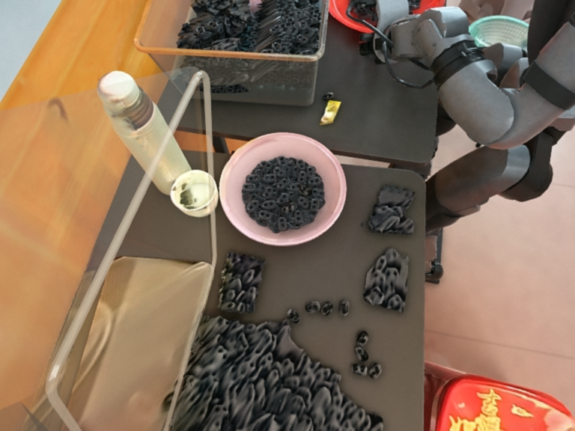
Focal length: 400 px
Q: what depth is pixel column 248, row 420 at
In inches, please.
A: I'd say 19.6 inches.
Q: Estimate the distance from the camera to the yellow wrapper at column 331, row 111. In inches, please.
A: 27.2 inches, roughly.
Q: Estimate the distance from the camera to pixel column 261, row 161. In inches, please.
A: It's roughly 25.5 inches from the lens.
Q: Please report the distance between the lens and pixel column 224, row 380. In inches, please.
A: Depth: 20.1 inches.
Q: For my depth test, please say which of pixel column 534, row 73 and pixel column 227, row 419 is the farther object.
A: I think pixel column 227, row 419.
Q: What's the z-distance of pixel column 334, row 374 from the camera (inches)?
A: Roughly 20.4 inches from the viewpoint.
